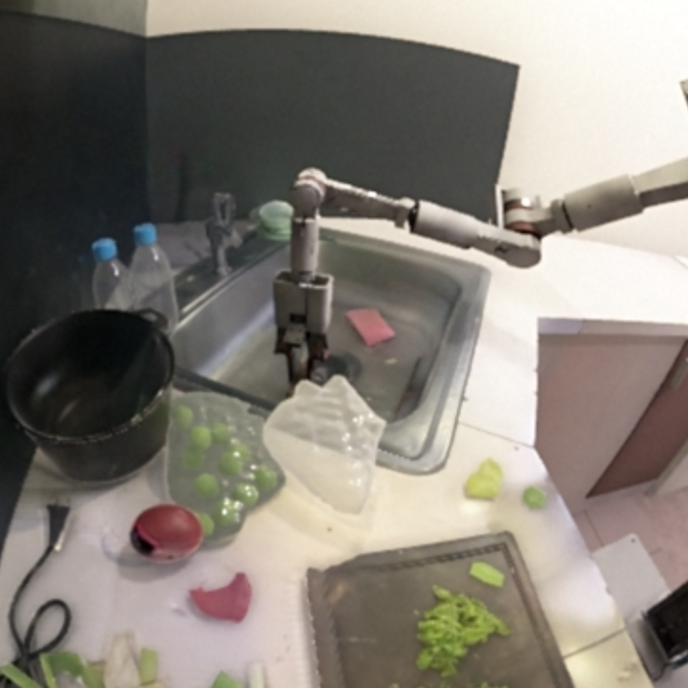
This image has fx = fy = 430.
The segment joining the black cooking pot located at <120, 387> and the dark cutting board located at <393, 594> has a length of 16.8 in.
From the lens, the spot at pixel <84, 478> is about 15.0 in away.
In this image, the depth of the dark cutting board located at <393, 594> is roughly 12.7 in.
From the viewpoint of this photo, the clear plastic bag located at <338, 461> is 15.6 in away.
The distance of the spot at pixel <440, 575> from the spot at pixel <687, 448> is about 62.6 in.
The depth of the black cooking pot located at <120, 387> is 20.5 in.
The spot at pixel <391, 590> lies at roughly 12.8 in from the camera.
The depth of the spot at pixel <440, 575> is 13.3 in.
